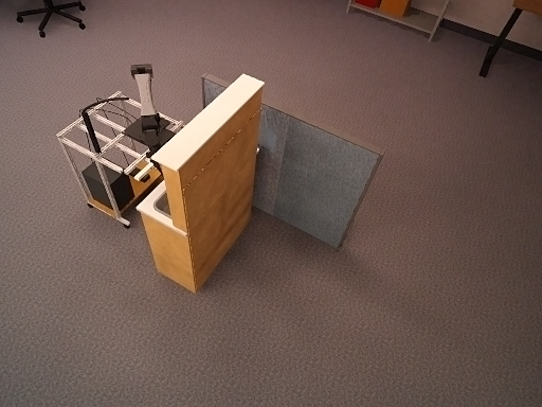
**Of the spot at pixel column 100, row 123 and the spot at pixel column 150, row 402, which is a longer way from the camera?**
The spot at pixel column 100, row 123.

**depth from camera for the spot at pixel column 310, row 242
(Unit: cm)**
Around 250 cm.

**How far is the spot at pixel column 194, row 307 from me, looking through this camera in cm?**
Around 216 cm.

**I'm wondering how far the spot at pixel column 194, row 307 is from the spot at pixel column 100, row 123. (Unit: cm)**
Around 172 cm.

